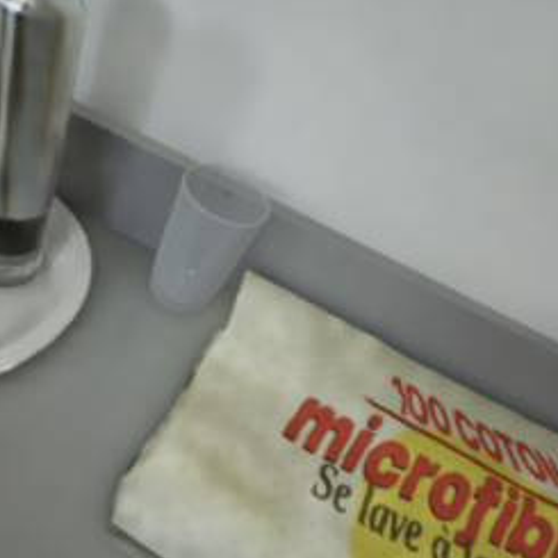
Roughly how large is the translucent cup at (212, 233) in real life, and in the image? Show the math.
Real span ≈ 13.0 cm
Edge pixels: (184, 314), (234, 171)
Span in the image = √((234 - 184)² + (314 - 171)²) = 151 px
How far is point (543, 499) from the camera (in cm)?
38.1
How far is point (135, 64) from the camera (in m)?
0.358
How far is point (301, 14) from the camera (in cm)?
31.3
